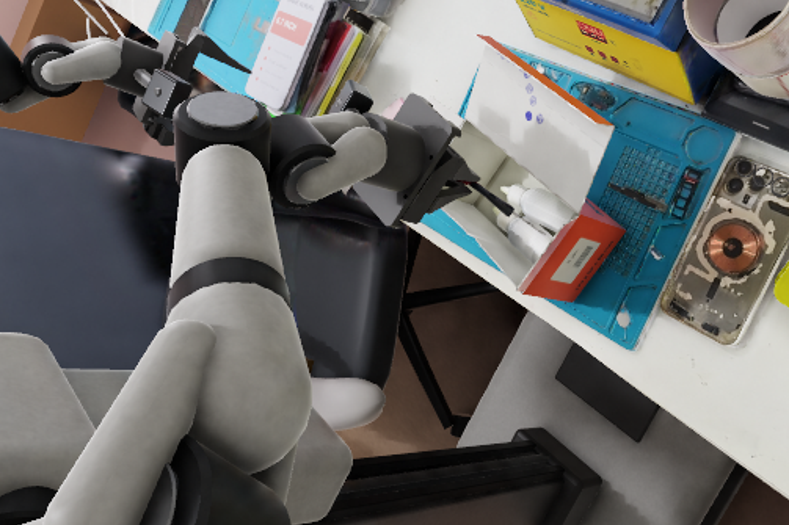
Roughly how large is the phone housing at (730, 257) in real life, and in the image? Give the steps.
Real size ≈ 16.1 cm
Edges: (695, 330), (775, 167)
Size in the image = sqrt((775 - 695)^2 + (330 - 167)^2) = 182 px
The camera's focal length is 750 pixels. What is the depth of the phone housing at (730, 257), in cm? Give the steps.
Distance = focal length * real size / size in the image = 750 * 16.1 / 182 = 66.3 cm
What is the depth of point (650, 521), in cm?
127.8
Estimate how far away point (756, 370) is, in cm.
64.9
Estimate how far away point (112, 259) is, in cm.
153.0
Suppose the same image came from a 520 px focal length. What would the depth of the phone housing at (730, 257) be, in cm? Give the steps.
Distance = focal length * real size / size in the image = 520 * 16.1 / 182 = 46.0 cm
